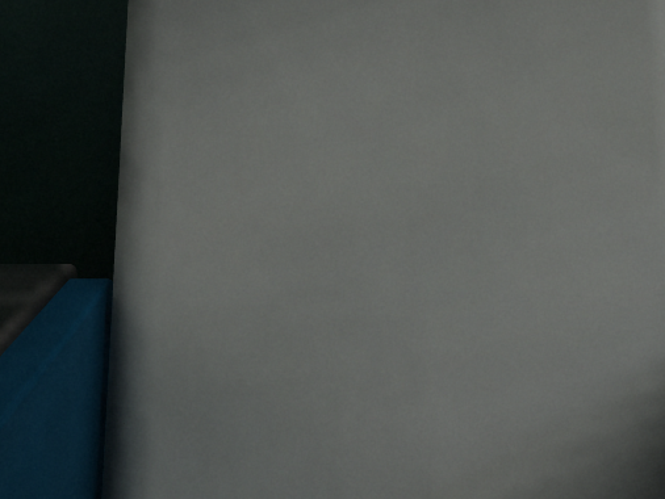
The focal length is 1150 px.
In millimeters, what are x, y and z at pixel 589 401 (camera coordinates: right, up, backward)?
(16, -10, -73)

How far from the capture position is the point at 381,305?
0.075 m

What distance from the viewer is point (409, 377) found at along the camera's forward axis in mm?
74

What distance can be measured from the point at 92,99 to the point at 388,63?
0.072 meters

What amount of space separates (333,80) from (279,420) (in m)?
0.023

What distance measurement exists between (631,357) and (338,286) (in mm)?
19

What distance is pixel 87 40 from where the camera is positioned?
5.81 inches

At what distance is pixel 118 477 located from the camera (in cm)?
7.4

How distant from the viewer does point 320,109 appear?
79 millimetres

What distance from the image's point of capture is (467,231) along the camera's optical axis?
0.076m

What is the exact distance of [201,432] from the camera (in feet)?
0.243

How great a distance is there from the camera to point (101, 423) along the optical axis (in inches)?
3.04

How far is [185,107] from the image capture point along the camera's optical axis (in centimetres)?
7.9

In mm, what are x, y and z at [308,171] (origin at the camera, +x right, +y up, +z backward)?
(-2, 5, -78)

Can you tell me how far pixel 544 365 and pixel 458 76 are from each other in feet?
0.067

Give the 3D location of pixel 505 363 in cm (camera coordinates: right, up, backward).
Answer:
(1.1, -0.7, -7.4)
